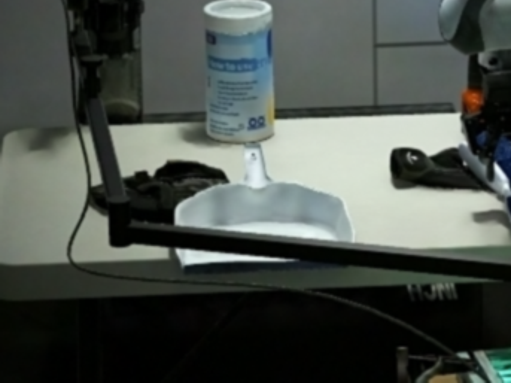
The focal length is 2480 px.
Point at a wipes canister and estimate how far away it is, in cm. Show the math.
Position in the image: (233, 61)
Opposite edges: (205, 86), (272, 85)
Size in the image = sqrt((272 - 205)^2 + (86 - 85)^2) = 67 px
True size ≈ 10.6 cm
Depth = focal length * true size / size in the image = 2480 * 10.6 / 67 = 392.4 cm
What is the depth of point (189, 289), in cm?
349.7
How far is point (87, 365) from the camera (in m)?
3.747
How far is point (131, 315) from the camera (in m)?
4.760
